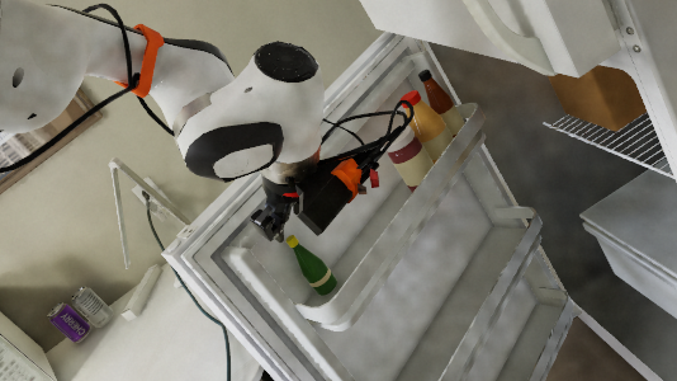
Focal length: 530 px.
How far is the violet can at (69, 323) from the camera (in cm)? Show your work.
Actual size ≈ 13.0 cm
Endpoints: (53, 307), (84, 337)
Apparent size = √((84 − 53)² + (337 − 307)²) = 43 px
Depth = focal length × actual size / apparent size = 530 × 13.0 / 43 = 160.2 cm
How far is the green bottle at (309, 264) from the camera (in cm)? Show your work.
Actual size ≈ 13.0 cm
Endpoints: (287, 236), (331, 291)
Apparent size = √((331 − 287)² + (291 − 236)²) = 70 px
Depth = focal length × actual size / apparent size = 530 × 13.0 / 70 = 98.4 cm
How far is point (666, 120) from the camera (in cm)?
56.3
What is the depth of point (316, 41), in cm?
159.1
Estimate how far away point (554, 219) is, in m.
1.38
